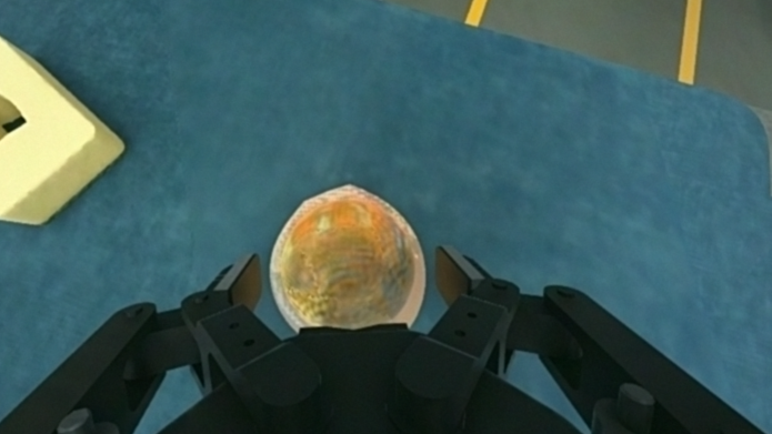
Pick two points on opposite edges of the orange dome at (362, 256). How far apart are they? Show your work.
Actual span ~ 9.1 cm
Edges: (271, 261), (421, 253)
Span in the image = sqrt((421 - 271)**2 + (261 - 253)**2) = 150 px
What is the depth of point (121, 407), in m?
0.08
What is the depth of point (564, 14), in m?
1.17
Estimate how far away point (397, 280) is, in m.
0.13
